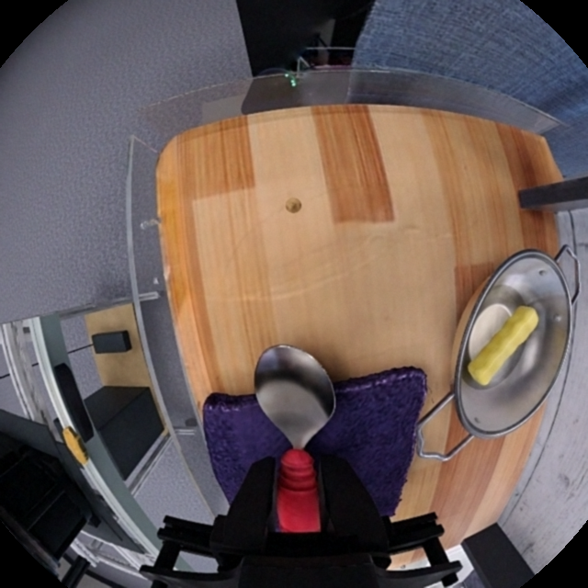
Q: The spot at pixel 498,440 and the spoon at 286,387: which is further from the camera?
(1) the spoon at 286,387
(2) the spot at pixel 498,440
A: 2
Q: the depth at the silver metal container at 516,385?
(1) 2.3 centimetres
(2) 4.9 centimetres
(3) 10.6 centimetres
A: 3
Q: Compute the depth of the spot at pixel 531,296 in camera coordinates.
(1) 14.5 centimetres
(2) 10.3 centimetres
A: 2
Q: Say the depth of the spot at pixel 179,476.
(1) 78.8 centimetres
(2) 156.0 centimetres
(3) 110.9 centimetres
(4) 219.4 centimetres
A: 1
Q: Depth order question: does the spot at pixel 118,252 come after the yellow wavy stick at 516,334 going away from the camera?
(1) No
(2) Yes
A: 2
